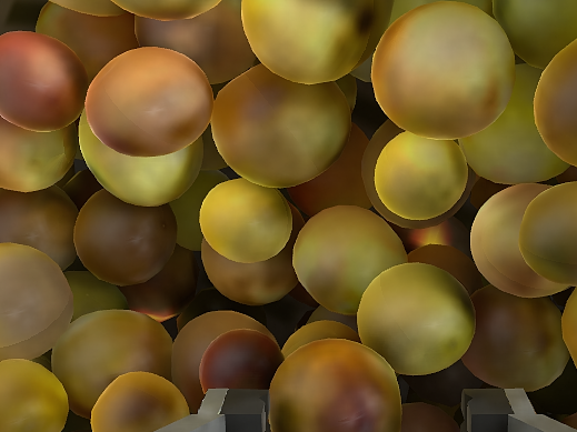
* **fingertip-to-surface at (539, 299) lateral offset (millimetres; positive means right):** 49
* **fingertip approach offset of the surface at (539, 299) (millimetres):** 33
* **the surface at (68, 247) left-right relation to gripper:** left
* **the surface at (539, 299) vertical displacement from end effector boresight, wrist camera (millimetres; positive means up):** 19
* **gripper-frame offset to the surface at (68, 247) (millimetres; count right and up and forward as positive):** [-94, 25, 69]
